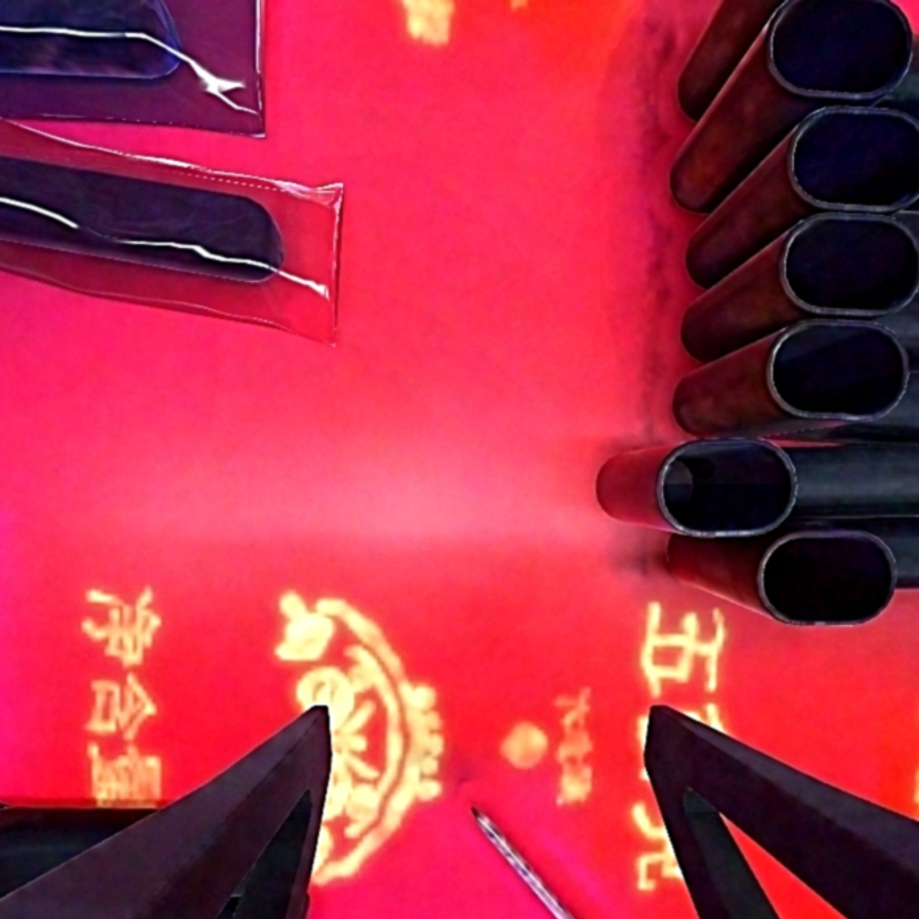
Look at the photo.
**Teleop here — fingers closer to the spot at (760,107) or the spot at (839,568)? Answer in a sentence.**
Looking at the spot at (760,107) and the spot at (839,568), the one closer to the robot's fingers is the spot at (839,568).

